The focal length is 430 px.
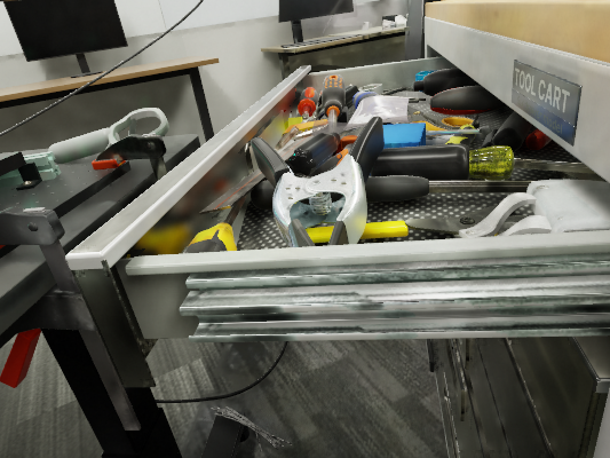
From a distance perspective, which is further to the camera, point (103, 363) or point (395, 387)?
point (395, 387)

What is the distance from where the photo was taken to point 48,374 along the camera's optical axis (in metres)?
1.35

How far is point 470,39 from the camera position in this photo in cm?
36.5

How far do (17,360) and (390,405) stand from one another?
2.818ft

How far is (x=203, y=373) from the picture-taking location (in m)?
1.26

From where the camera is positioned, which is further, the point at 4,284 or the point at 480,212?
the point at 4,284

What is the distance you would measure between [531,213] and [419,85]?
37.5 cm

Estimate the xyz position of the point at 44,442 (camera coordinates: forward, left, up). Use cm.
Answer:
(112.1, 66.9, -54.8)

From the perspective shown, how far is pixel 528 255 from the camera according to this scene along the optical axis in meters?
0.16

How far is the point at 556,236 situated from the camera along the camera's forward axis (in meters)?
0.16

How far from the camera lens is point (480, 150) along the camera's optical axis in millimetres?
316

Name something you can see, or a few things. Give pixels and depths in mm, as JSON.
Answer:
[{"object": "drawer", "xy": [511, 394], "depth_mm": 291}, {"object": "clear plastic bag", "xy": [397, 107], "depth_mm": 468}]

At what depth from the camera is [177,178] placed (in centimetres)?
25.0

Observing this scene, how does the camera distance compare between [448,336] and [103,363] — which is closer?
[448,336]

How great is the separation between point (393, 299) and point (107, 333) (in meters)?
0.12

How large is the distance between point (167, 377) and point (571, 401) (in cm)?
124.7

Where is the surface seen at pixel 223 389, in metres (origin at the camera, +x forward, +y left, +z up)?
(1.194, 0.223, -0.443)

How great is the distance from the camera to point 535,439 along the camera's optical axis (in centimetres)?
24.5
